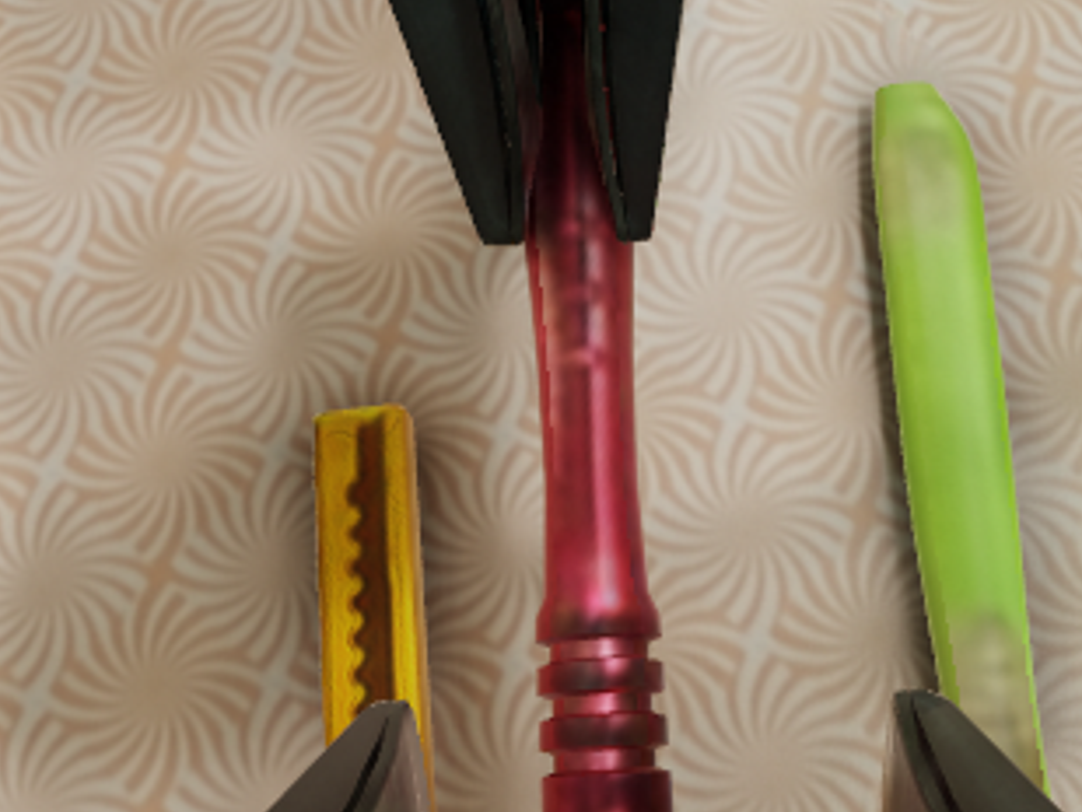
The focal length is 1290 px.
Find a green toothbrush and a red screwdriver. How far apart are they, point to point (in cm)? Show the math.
Green toothbrush: at (922, 236), depth: about 18.7 cm
Red screwdriver: at (579, 351), depth: about 11.4 cm
Difference across the image: about 5.2 cm
Depth difference = 18.7 - 11.4 = 7.3 cm
Total distance = sqrt(difference across the image^2 + depth difference^2) = sqrt(5.2^2 + 7.3^2) = 9.0 cm
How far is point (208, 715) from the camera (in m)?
0.184
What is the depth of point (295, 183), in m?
0.208
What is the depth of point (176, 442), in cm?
19.6
